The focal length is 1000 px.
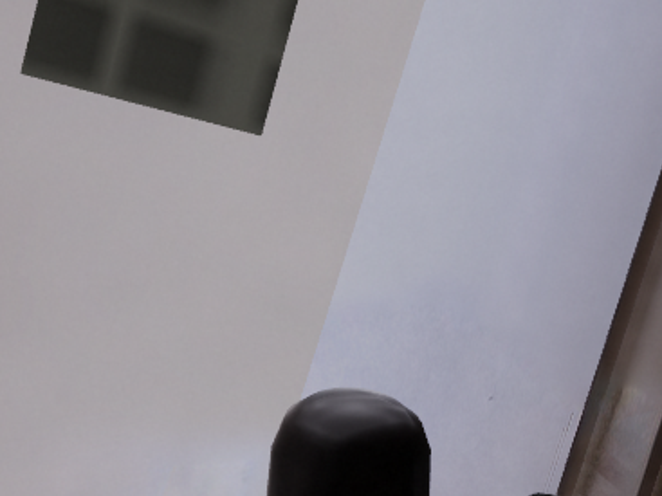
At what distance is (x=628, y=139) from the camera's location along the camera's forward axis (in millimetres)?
485

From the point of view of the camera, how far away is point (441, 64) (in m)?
0.565

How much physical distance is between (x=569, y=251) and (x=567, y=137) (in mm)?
58

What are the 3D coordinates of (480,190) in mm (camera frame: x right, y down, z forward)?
(80, -31, 538)

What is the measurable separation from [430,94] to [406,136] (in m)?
0.027

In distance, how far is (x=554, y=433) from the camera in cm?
49.3

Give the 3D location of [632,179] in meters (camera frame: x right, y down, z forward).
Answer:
(0.145, -0.033, 0.482)

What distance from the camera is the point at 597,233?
0.490 metres

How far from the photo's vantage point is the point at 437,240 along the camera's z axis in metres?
0.553

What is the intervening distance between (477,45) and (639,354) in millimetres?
198

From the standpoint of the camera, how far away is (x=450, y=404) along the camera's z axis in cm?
53.5

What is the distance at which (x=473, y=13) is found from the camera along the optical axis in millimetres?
554

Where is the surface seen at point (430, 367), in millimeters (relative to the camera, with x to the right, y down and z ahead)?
(54, 65, 546)

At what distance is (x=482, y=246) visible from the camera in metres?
0.533

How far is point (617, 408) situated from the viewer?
1.477 ft

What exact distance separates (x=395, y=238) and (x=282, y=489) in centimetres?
47.8

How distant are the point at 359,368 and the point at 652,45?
23.7 centimetres
